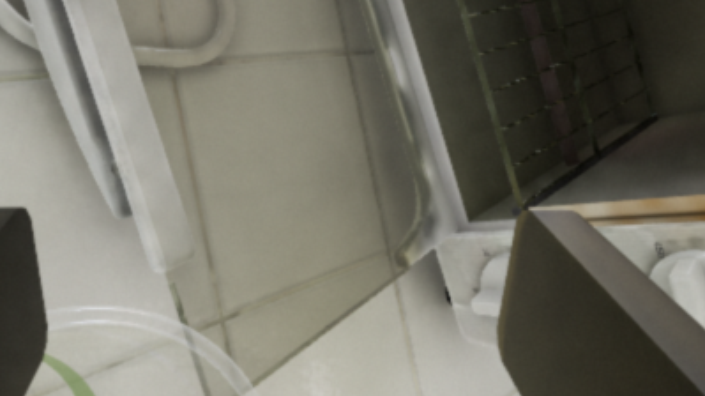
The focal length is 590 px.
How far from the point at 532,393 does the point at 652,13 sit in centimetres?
41.2

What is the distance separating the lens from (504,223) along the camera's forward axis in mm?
302

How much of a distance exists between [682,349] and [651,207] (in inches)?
8.76

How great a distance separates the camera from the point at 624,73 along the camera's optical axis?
0.442 meters

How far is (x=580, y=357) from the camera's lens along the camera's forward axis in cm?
6.5

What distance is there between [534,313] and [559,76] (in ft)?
1.173

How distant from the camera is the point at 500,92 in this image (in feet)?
1.148

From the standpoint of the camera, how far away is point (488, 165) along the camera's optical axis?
0.333 metres

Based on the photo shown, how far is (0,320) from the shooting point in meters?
0.061

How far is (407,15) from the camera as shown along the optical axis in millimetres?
296

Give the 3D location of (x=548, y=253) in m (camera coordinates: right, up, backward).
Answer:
(0.021, -0.006, -0.070)

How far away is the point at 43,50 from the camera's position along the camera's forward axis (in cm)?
19.0

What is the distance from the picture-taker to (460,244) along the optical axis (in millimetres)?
316

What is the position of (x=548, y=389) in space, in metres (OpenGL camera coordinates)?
(0.021, -0.021, -0.071)

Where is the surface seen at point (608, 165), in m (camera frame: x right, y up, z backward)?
(0.136, 0.020, -0.350)
